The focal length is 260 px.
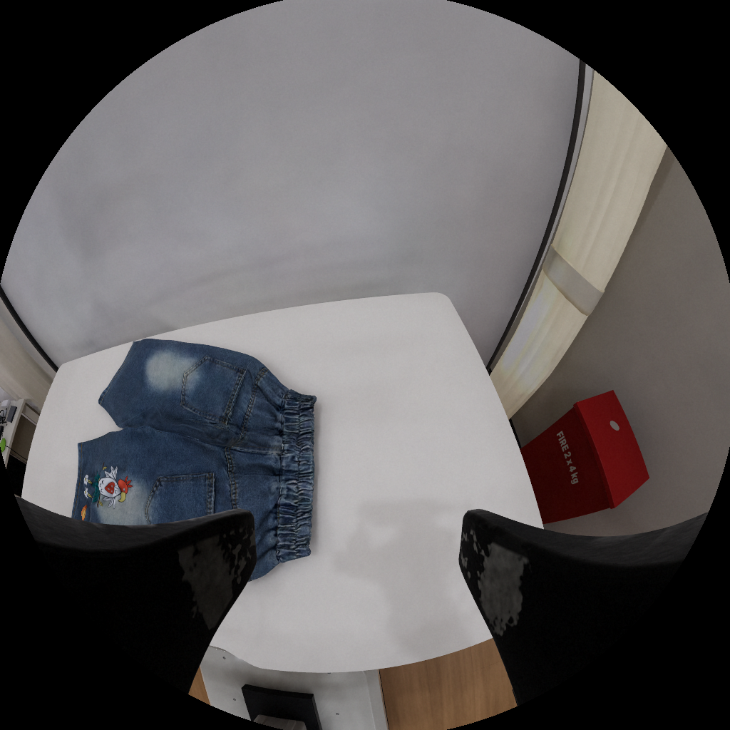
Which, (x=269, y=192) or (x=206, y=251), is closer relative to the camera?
(x=269, y=192)

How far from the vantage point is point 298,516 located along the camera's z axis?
0.824 feet

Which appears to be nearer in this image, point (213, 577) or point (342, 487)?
point (213, 577)

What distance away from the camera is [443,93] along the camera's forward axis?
0.226 metres

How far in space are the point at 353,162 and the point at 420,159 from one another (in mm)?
113

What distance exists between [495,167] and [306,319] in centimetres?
47.1

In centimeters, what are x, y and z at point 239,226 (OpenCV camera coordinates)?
(-22.2, -24.6, 37.5)

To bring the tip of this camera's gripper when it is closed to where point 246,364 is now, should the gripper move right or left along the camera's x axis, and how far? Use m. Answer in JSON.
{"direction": "left", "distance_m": 0.183}

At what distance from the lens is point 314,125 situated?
0.863ft

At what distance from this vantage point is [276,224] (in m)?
0.391

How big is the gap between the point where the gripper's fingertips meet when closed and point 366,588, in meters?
0.249

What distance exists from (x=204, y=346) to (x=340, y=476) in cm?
33.1

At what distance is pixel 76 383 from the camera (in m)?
0.381

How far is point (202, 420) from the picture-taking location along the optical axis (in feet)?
1.107

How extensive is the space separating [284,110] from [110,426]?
636 millimetres

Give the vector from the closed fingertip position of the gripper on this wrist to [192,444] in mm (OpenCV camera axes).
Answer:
(-243, 57, 231)

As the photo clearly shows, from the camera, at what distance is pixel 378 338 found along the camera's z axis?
0.439m

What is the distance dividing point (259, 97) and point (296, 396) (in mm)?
454

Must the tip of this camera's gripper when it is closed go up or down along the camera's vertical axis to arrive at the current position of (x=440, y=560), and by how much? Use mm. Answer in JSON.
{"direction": "down", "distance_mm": 174}

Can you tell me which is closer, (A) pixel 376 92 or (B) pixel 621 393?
(A) pixel 376 92

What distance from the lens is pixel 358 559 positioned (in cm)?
23.9

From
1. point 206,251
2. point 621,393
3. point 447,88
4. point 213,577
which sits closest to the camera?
point 213,577

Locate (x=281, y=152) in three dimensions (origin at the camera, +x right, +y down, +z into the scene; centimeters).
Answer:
(-12.9, -32.9, 28.9)

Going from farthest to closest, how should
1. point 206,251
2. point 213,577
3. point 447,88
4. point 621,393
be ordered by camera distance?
point 621,393 > point 206,251 > point 447,88 > point 213,577

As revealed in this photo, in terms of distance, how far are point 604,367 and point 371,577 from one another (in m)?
0.783

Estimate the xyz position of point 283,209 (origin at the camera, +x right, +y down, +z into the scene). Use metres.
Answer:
(-0.140, -0.265, 0.371)

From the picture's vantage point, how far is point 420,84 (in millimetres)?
216
